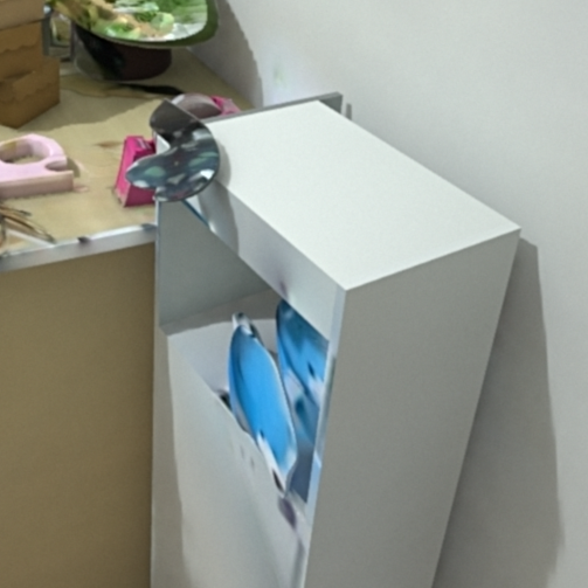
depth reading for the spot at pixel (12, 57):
113.6 cm
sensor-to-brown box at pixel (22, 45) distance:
113.7 cm
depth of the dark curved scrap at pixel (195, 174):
83.8 cm
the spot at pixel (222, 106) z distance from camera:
103.8 cm
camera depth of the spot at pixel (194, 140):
89.4 cm
